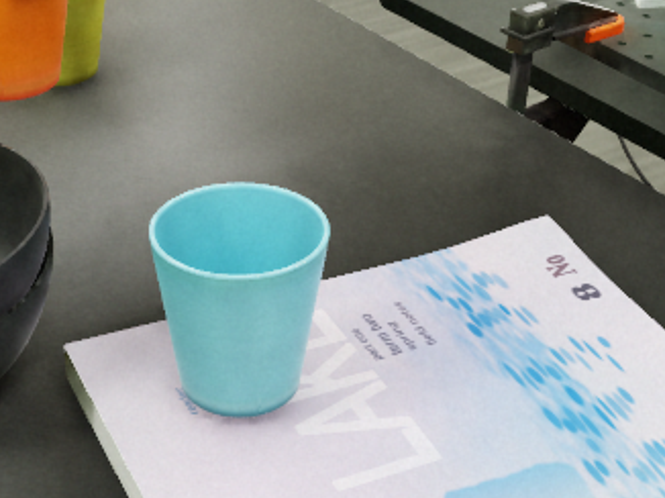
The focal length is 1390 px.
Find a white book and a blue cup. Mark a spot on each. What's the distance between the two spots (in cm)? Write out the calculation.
White book: at (394, 494), depth ≈ 58.7 cm
Blue cup: at (258, 278), depth ≈ 56.7 cm
Gap across the image ≈ 10.9 cm
Depth gap = 58.7 - 56.7 = 2.0 cm
Straight-line distance = √(gap across the image² + depth gap²) = √(10.9² + 2.0²) = 11.1 cm
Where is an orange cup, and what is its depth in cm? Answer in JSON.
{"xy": [3, 27], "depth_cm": 66.5}
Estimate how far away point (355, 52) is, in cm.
101.1
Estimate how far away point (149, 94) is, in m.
0.947
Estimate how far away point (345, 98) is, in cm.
94.5
